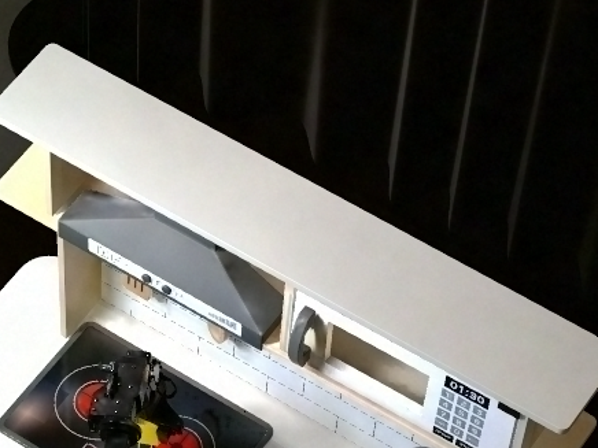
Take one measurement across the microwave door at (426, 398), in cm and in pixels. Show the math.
True size ≈ 26.1 cm
Edge pixels: (292, 324), (511, 445)
Size in pixels = sqrt((511 - 292)^2 + (445 - 324)^2) = 250 px
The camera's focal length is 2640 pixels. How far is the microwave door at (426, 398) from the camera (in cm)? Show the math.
Distance = focal length * true size / size in pixels = 2640 * 26.1 / 250 = 275.6 cm
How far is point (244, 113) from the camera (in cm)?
405.6
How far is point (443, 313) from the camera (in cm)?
272.6
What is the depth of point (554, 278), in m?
3.92
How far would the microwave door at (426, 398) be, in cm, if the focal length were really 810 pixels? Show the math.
Distance = focal length * true size / size in pixels = 810 * 26.1 / 250 = 84.6 cm
